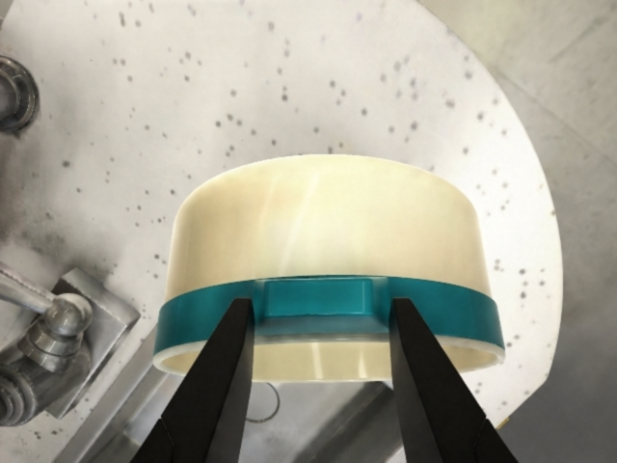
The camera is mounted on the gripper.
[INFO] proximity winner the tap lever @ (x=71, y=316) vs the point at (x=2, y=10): the tap lever @ (x=71, y=316)
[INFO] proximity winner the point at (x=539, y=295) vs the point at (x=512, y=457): the point at (x=512, y=457)
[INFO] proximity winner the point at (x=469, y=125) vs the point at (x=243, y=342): the point at (x=243, y=342)
